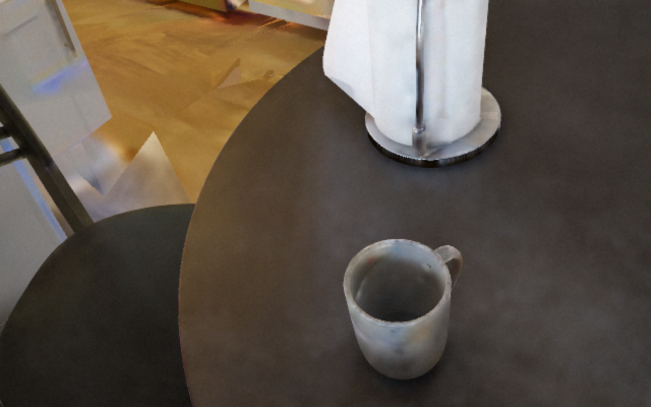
Estimate how far pixel <632, 267> lies from the silver paper towel holder at pixel <480, 144> in the physical scene. Measure in millimetres.
Answer: 218
What is the depth value of the silver paper towel holder at pixel <480, 144> in millimetres?
Answer: 784
Which is more close to camera, pixel <477, 81> or pixel <627, 36>?
Answer: pixel <477, 81>
Give the depth of the gray mug at pixel <413, 306> relative to the camera. Measure in millimetres.
Answer: 635
Please compute the straight-line distance between the gray mug at pixel <413, 306> and pixel <608, 110>. Measure in millimetres.
Answer: 388
What's the range from the camera to pixel <605, 292> in millimetres?
Answer: 643
